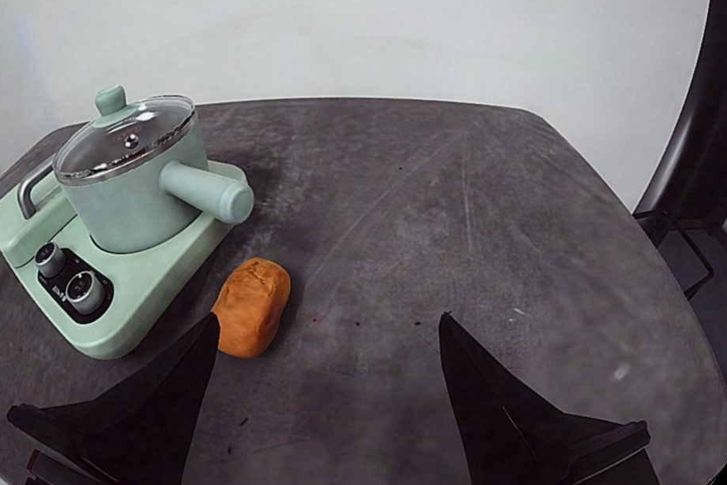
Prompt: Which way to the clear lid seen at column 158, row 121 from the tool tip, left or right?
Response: left

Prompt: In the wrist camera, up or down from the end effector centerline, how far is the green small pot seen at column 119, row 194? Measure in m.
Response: up: 0.010

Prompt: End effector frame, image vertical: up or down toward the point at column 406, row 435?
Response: down

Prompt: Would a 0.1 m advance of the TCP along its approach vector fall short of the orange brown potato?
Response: no

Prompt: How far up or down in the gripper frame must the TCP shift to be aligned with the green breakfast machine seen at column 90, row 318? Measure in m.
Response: down: 0.071

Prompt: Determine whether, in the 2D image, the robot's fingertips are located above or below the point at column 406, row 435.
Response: above

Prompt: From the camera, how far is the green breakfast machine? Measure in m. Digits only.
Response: 0.190

